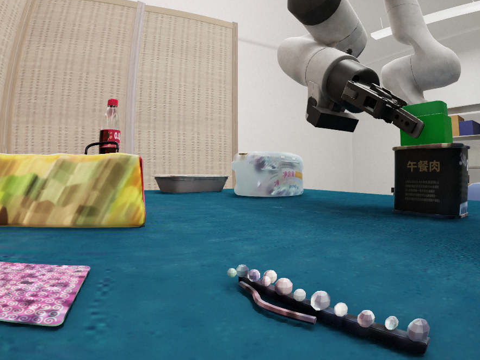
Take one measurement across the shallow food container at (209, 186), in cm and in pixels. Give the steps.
Actual size ≈ 17.7 cm
Edges: (157, 184), (224, 184)
Size in the image = 224 - 157 = 67 px
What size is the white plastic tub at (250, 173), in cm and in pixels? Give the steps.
Actual size ≈ 15.2 cm
Edges: (235, 174), (302, 174)
Size in the image = 302 - 235 = 67 px
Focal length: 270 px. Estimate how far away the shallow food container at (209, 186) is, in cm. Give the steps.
Depth = focal length * actual size / size in the image = 270 * 17.7 / 67 = 71.3 cm
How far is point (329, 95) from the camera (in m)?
0.392
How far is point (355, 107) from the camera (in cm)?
37.0
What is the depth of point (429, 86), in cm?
58.3
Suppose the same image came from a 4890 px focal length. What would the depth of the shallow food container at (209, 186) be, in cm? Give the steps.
Depth = focal length * actual size / size in the image = 4890 * 17.7 / 67 = 1291.8 cm
